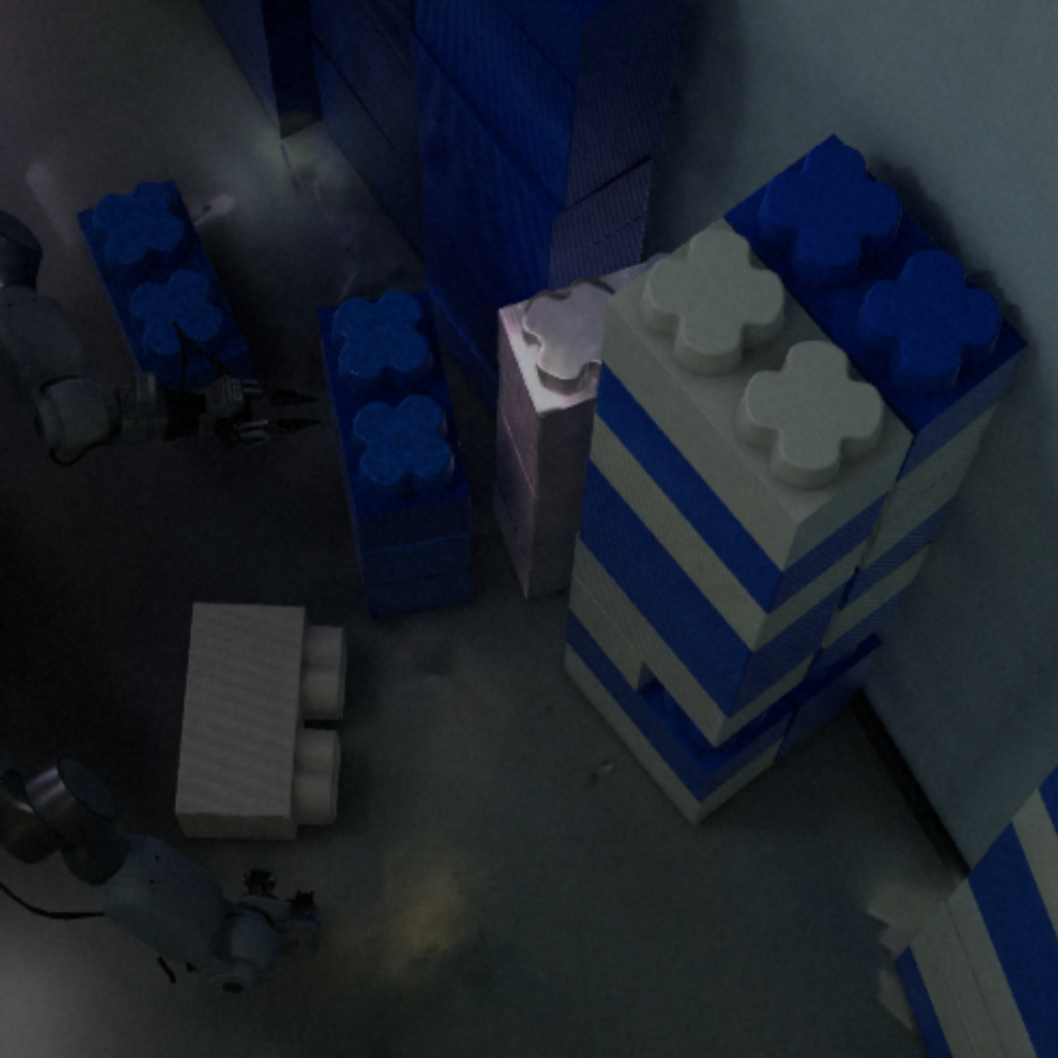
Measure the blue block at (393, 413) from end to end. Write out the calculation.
Physical size: about 33.0 cm
Opposite edges: (372, 300), (418, 541)
Apparent size = sqrt((418 - 372)^2 + (541 - 300)^2) = 245 px
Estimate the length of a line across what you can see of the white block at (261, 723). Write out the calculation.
Physical size: about 32.2 cm
Opposite edges: (253, 839), (270, 606)
Apparent size = sqrt((270 - 253)^2 + (839 - 606)^2) = 234 px
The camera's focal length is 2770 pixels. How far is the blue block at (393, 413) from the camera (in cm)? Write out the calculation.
Distance from the camera = focal length * physical size / apparent size = 2770 * 33.0 / 245 = 373.1 cm
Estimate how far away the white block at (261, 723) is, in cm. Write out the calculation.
Distance from the camera = focal length * physical size / apparent size = 2770 * 32.2 / 234 = 381.2 cm
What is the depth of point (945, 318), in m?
2.704
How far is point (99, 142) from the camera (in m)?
4.204
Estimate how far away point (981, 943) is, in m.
3.373
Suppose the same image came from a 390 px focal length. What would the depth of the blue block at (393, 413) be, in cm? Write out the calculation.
Distance from the camera = focal length * physical size / apparent size = 390 * 33.0 / 245 = 52.5 cm
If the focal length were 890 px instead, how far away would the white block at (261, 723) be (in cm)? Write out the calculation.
Distance from the camera = focal length * physical size / apparent size = 890 * 32.2 / 234 = 122.5 cm
